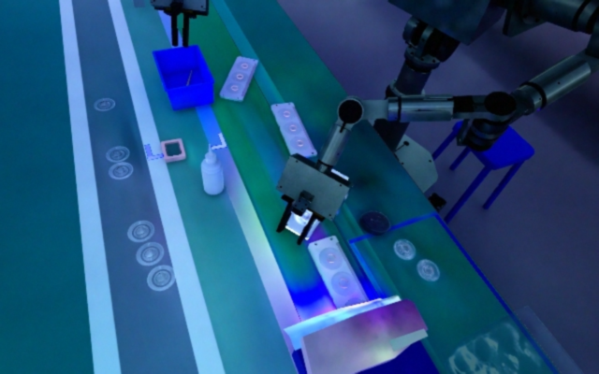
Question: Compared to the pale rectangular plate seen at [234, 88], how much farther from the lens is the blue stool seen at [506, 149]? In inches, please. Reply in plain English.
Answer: Close to 18.6 inches.

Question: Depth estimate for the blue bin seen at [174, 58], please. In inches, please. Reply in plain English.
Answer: It's about 41.8 inches away.

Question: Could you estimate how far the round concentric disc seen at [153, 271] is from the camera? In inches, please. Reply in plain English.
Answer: I'd estimate 27.8 inches.

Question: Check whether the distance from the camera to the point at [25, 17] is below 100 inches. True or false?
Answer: true

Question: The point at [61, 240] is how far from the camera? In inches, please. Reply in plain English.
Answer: Looks like 28.4 inches.

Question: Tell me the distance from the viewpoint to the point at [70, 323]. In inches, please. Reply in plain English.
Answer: I'd estimate 24.8 inches.

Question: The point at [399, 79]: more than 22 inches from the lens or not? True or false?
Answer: true

